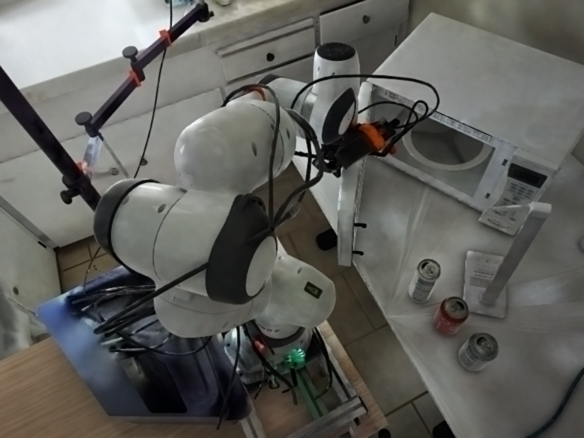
How far is the white desk lamp near (488, 296) to the spot at (21, 217)? Tell me briefly. Answer: Just about 189.6 centimetres.
is the camera less than 50 centimetres away from the spot at (568, 48) Answer: No.
how far is it the gray can near (475, 360) to the silver can near (428, 268)
Tell me briefly. Answer: Somewhere around 22.7 centimetres.
What depth does the camera see the red can near (449, 325) at? Tell me briefly. Answer: 104.7 centimetres, roughly.
Depth reading at the white desk lamp near (488, 296)? Tell me briefly. Answer: Its depth is about 109.8 centimetres.
Depth to the spot at (277, 37), please. Tell me briefly. Answer: Roughly 170.5 centimetres.
Distance, the spot at (277, 37) to the red can near (449, 325)? Tell me briefly. Answer: The distance is about 125.2 centimetres.
Which is nearest the camera out of the spot at (253, 141) and the silver can near (428, 268)? Tell me briefly. Answer: The spot at (253, 141) is closest.
